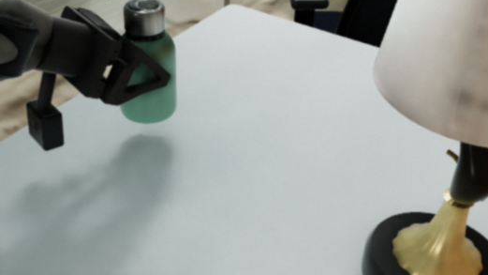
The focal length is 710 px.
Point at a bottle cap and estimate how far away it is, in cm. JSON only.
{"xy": [151, 15], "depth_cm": 76.1}
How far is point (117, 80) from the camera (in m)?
0.723
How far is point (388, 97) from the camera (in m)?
0.549
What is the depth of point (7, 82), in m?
2.366
